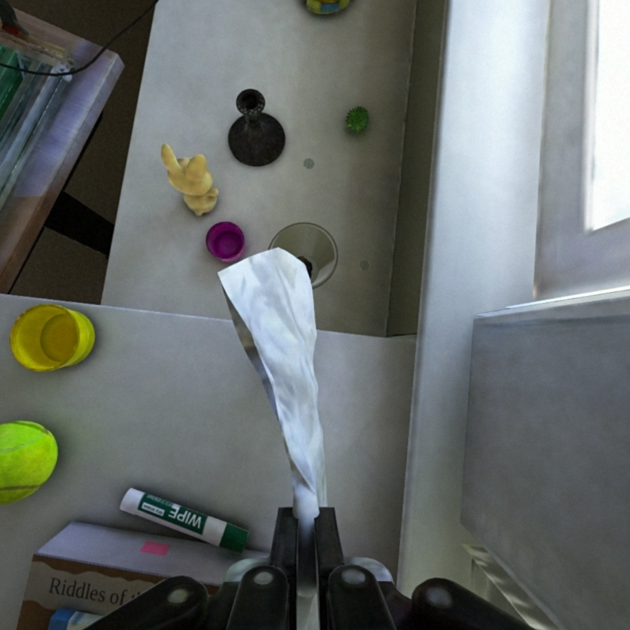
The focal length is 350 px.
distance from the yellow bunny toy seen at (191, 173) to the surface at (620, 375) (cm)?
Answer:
46.9
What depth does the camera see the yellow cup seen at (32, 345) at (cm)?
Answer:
31.4
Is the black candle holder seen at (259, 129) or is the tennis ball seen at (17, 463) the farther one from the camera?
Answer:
black candle holder
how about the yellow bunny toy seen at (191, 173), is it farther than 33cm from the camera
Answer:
yep
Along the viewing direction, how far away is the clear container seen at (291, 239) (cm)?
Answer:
50.7
